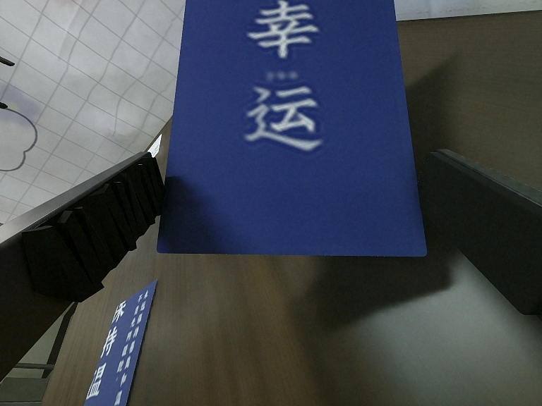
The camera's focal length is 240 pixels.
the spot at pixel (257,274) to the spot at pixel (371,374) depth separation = 6.8cm
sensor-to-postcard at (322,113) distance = 9.3cm
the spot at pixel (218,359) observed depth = 14.7cm
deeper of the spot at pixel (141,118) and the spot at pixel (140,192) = the spot at pixel (141,118)
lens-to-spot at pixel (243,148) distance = 9.1cm
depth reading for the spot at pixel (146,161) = 7.7cm
